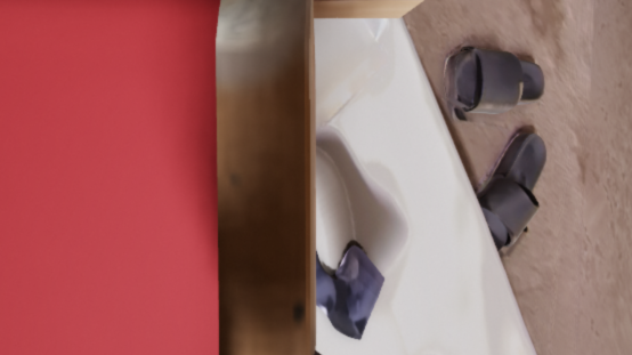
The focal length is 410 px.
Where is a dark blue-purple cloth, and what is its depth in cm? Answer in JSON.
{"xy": [361, 277], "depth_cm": 52.7}
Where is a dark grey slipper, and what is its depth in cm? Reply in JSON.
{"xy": [494, 85], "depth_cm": 71.0}
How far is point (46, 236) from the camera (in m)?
0.200
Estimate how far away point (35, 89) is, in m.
0.200
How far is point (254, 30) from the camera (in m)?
0.142
